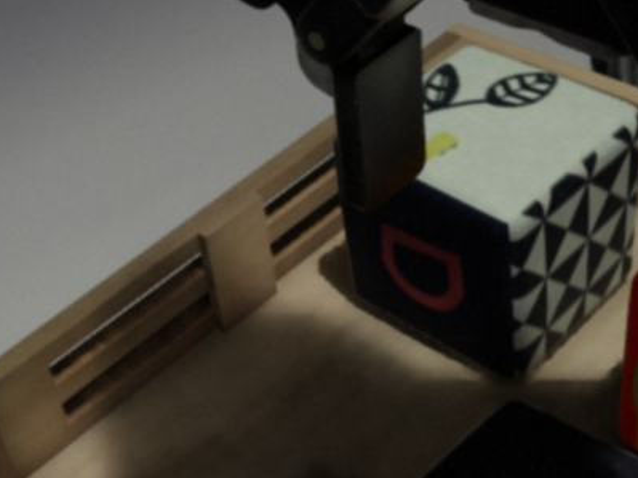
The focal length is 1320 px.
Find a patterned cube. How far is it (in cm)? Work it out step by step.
Pixel: (483, 203)
Endpoints: (415, 329), (552, 73)
Apparent span = sqrt((552 - 415)**2 + (329 - 73)**2) = 290 px
Real span ~ 10.3 cm
Depth = focal length * real span / apparent span = 1320 * 10.3 / 290 = 46.9 cm
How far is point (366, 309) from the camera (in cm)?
51.8
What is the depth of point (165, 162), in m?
0.609
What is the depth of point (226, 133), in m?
0.619
